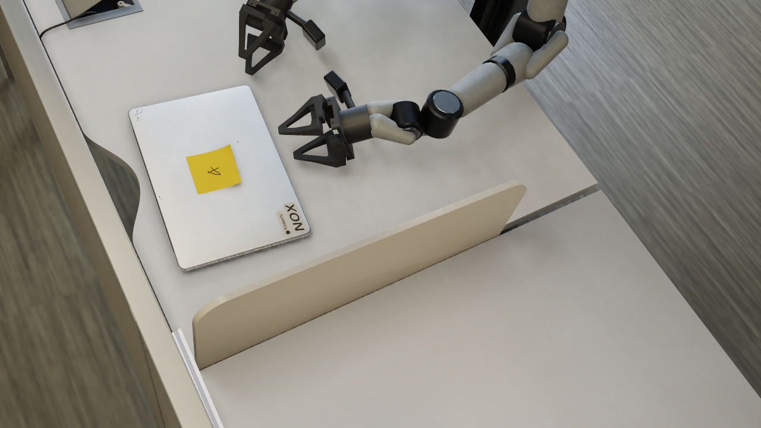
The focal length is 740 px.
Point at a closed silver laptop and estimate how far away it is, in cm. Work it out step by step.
Pixel: (263, 193)
Edges: (153, 194), (278, 152)
Apparent size = √((278 − 153)² + (194 − 152)²) = 132 px
Actual size ≈ 21.9 cm
Depth = focal length × actual size ÷ apparent size = 740 × 21.9 ÷ 132 = 122.8 cm
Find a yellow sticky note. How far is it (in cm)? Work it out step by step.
Pixel: (213, 164)
Edges: (192, 176), (235, 163)
Apparent size = √((235 − 192)² + (176 − 163)²) = 45 px
Actual size ≈ 7.4 cm
Depth = focal length × actual size ÷ apparent size = 740 × 7.4 ÷ 45 = 121.7 cm
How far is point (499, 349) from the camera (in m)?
1.176
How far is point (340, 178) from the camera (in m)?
1.299
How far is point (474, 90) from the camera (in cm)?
124.5
